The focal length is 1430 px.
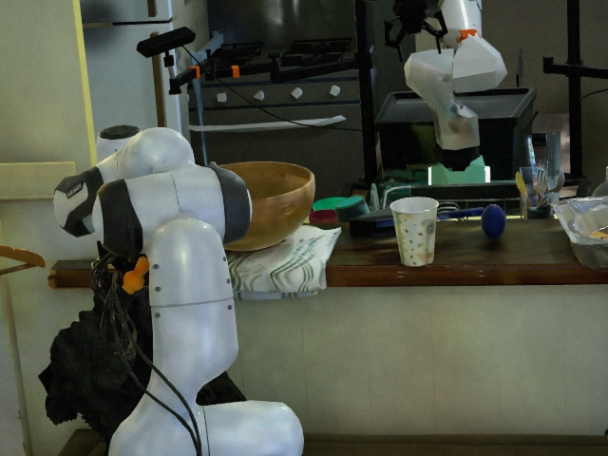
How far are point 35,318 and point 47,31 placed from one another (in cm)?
59.0

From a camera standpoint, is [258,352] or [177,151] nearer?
[177,151]

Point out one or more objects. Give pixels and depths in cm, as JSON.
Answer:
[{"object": "paper cup", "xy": [421, 249], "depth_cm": 264.2}, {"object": "dark rectangular block", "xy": [375, 227], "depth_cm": 281.4}, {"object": "wooden clothes hanger", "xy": [22, 255], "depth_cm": 250.7}]

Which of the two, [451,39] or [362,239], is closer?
[362,239]

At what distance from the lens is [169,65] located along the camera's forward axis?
11.554 ft

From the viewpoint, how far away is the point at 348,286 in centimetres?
269.3

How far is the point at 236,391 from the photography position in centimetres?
263.2

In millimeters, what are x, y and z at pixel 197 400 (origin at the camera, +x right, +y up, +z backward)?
(-188, -304, -2528)

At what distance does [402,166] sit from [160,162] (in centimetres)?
196.1

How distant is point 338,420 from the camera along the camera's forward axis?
2.87 meters

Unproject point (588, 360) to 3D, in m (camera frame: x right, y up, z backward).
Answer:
(0.544, -0.254, -2.745)

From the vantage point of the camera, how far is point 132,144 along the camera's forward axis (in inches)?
79.58

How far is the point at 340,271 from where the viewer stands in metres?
2.69

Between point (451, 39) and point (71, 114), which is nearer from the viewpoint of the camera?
point (71, 114)

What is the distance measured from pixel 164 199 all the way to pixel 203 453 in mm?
342

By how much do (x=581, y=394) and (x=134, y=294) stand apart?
899 millimetres

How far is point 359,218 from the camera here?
111.57 inches

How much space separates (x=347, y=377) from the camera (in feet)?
9.29
